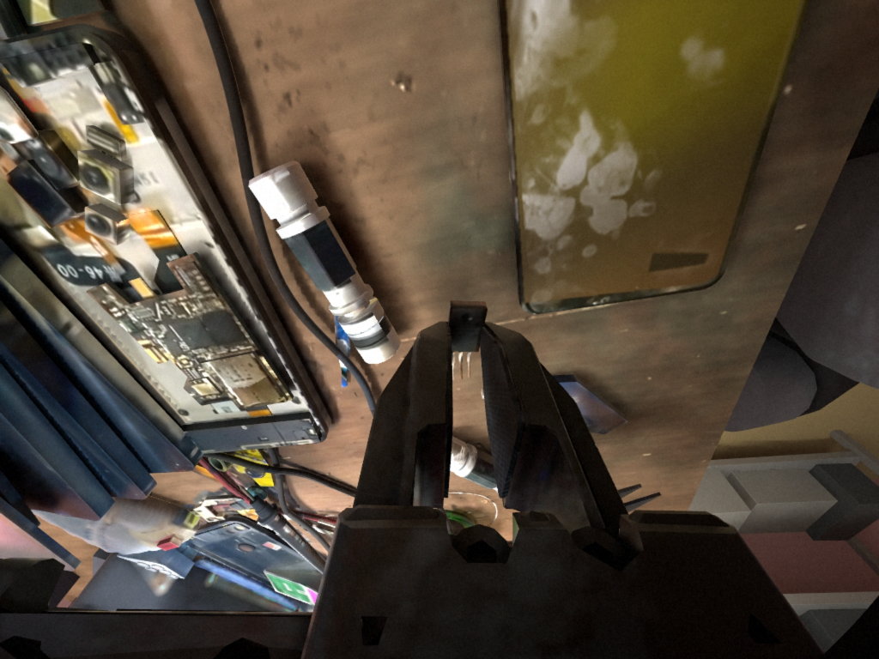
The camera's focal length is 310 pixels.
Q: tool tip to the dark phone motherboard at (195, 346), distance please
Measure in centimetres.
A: about 11 cm
